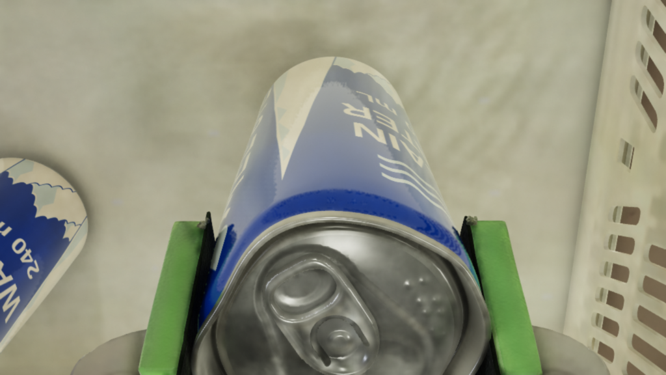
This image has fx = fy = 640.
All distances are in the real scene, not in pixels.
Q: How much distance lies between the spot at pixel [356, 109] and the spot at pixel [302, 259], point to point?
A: 2.4 inches
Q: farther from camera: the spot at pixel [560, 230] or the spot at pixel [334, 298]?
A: the spot at pixel [560, 230]
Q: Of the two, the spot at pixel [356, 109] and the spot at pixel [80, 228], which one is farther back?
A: the spot at pixel [80, 228]
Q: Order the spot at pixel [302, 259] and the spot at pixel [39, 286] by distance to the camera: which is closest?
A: the spot at pixel [302, 259]
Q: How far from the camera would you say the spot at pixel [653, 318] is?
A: 11.8 inches
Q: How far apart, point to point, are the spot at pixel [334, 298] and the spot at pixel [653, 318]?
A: 9.7 inches
